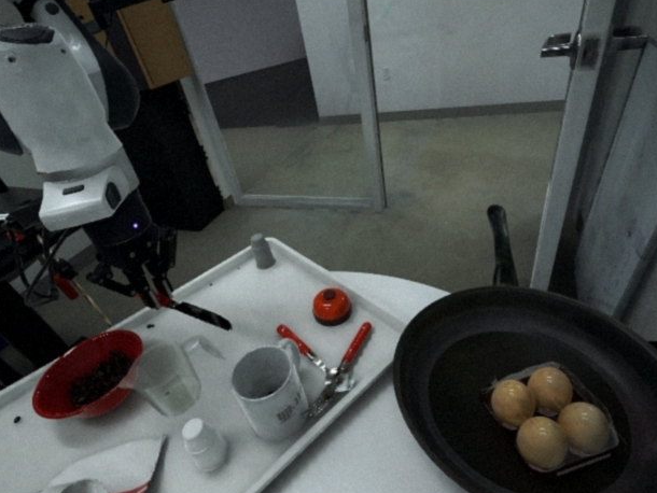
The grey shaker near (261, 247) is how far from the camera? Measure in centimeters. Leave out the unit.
76.3

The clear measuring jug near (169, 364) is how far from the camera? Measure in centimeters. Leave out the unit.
56.1

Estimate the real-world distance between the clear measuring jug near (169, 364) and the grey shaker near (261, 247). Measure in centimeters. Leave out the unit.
29.2

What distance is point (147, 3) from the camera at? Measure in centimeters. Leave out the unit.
180.3

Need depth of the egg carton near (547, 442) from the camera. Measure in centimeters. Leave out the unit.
35.9

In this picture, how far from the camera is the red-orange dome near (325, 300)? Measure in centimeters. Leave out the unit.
61.8

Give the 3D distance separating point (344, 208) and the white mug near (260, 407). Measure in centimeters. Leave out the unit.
201.6

